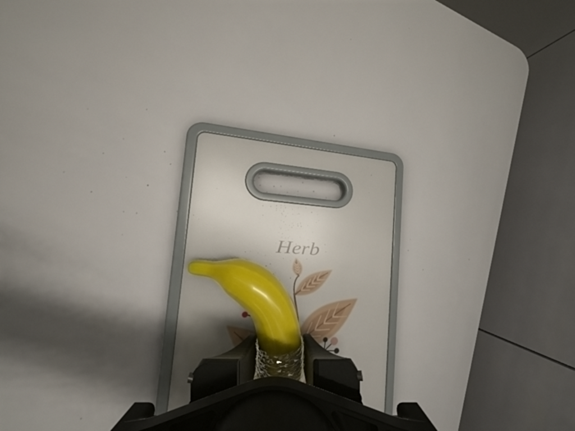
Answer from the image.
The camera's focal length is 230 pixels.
How far from the camera would you say the yellow banana located at [276, 349] is? Measure in centimeters. Number only.
Answer:
16.1
Tell me the distance from the camera to pixel [550, 383]. Measure in centimeters. Number only.
Answer:
22.7
What's the as-the-crow-flies distance from pixel [116, 127] to the yellow banana located at [276, 349]? Measure in centimeters. Number only.
Answer:
23.5
Work out how far pixel [116, 127] is from the camera's viewpoint. Measure in centimeters. Number only.
Answer:
21.2
